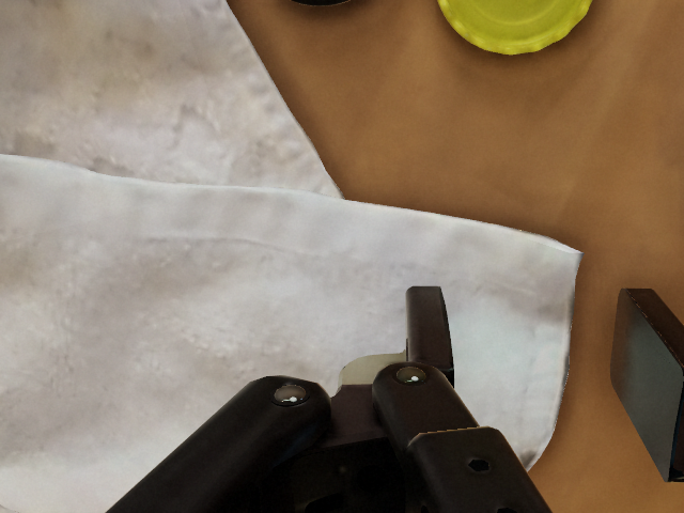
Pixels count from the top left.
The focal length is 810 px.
Where is the spot at pixel (554, 128) left-right relative to the gripper fingers, and how far, in centimeters?
right 0.5cm
Give the horizontal offset in the image from the fingertips to the spot at pixel (60, 467). Give it in centimeters.
left 11.0cm
In the gripper frame, how far must I translate up or down so I'm aligned with the spot at pixel (60, 467), in centimeters?
down 4.8cm
by how far is the spot at pixel (554, 128) above or below the gripper axis in the wrist cam image
Give it in centimeters.
up 3.9cm
